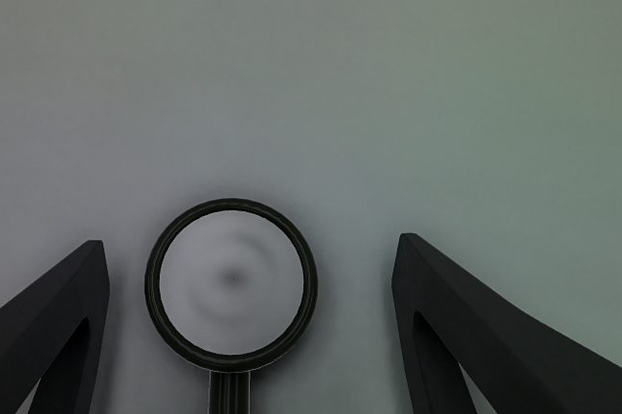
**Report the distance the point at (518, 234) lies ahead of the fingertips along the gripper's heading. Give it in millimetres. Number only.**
18

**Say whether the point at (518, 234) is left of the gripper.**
No

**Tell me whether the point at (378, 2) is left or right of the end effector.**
right

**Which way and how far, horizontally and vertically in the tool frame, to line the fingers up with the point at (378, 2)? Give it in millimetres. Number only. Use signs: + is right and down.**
38, -28

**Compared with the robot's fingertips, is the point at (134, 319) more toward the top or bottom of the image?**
Bottom

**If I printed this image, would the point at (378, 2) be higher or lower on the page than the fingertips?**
Higher

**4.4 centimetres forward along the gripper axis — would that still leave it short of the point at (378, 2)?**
Yes

